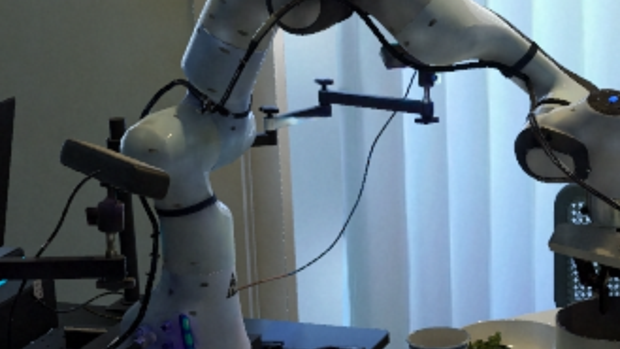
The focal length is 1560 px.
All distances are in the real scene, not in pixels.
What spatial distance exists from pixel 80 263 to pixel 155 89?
68.21 inches

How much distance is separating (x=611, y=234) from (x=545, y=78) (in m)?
0.247

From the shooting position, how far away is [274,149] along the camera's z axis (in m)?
3.523

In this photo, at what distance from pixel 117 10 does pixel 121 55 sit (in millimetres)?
97

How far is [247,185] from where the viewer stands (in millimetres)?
3502

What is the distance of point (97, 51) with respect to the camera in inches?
132.29

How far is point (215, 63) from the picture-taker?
2.192 meters

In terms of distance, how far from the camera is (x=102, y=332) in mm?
2520

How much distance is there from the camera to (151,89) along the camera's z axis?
132.95 inches

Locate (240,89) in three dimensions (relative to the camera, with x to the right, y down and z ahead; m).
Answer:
(-0.099, -0.121, 2.224)

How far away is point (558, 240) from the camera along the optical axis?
211.5cm

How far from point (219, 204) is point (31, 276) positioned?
65.5 cm

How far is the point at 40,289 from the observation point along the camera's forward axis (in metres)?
2.634

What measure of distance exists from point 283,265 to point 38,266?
1.926 m

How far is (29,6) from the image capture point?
3340 mm

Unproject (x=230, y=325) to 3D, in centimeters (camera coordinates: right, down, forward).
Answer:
(-11.9, 22.7, 234.6)

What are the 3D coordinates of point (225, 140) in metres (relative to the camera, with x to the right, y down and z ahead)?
(-0.125, -0.050, 2.295)
